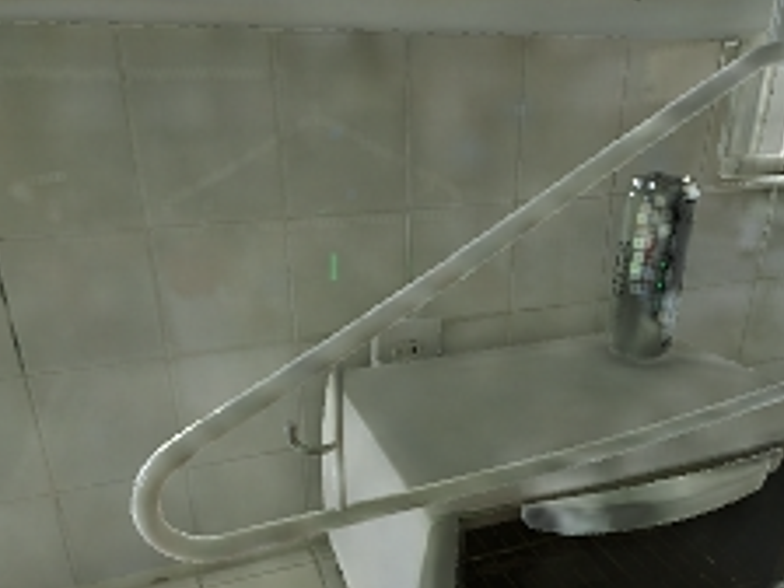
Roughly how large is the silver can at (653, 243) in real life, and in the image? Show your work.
Real size ~ 16.5 cm
Endpoints: (637, 360), (664, 171)
Size in pixels = sqrt((664 - 637)**2 + (360 - 171)**2) = 191 px
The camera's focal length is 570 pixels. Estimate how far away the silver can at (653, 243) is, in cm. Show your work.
Distance from the camera = focal length * real size / size in pixels = 570 * 16.5 / 191 = 49.2 cm
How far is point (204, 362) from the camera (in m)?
0.499
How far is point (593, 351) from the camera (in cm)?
53.7
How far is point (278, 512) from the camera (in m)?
0.574
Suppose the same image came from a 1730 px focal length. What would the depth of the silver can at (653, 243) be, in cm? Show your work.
Distance from the camera = focal length * real size / size in pixels = 1730 * 16.5 / 191 = 149.5 cm
